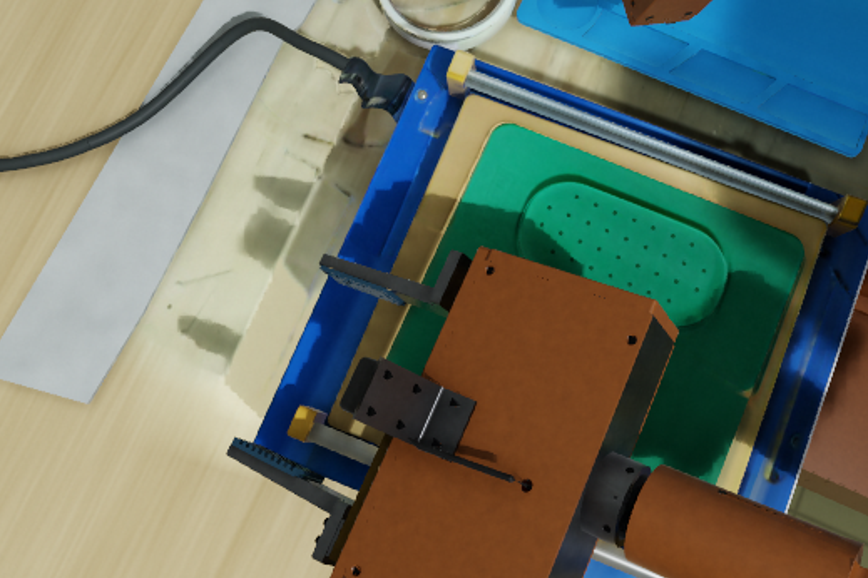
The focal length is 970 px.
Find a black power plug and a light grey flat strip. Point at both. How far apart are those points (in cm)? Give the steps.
Black power plug: pixel (392, 91), depth: about 60.4 cm
Light grey flat strip: pixel (184, 142), depth: about 67.2 cm
Offset across the image: about 15.2 cm
Depth offset = 67.2 - 60.4 = 6.8 cm
Distance = sqrt(offset across the image^2 + depth offset^2) = sqrt(15.2^2 + 6.8^2) = 16.7 cm
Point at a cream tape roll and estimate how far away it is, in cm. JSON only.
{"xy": [397, 22], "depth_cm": 67.5}
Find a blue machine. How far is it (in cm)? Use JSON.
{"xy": [432, 184], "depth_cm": 54.4}
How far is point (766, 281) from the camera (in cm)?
52.6
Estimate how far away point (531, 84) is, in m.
0.583
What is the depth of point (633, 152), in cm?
54.6
